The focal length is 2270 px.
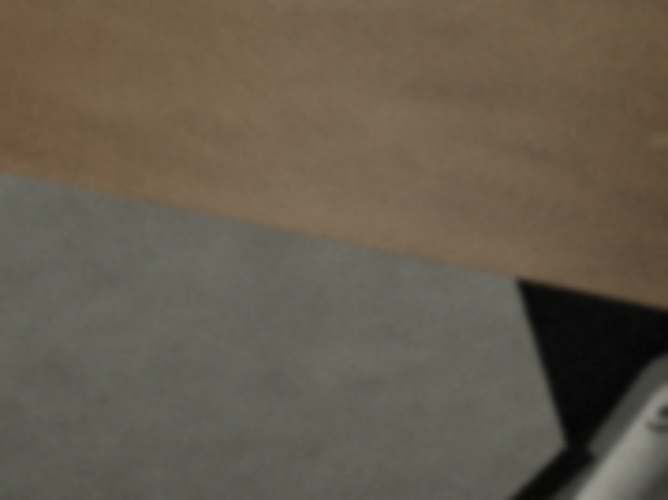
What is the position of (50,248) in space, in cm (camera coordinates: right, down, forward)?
(-21.5, -0.1, 171.8)

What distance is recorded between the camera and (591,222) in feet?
1.747

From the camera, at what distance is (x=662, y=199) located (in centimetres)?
53.1

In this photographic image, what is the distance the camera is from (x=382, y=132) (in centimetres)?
49.1

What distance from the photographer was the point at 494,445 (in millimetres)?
2080

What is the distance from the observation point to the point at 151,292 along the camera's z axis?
70.43 inches

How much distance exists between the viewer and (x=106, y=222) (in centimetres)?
170.6

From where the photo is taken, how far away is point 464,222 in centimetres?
52.3

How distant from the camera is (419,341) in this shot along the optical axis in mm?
1918

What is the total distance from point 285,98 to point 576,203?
86 millimetres

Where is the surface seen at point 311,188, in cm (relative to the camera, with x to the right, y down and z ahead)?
(-0.5, -1.4, 50.2)

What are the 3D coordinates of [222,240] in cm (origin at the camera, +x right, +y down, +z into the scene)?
(-8.6, -0.7, 175.2)

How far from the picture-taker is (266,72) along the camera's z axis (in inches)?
18.41

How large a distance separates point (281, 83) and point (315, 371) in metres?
1.459
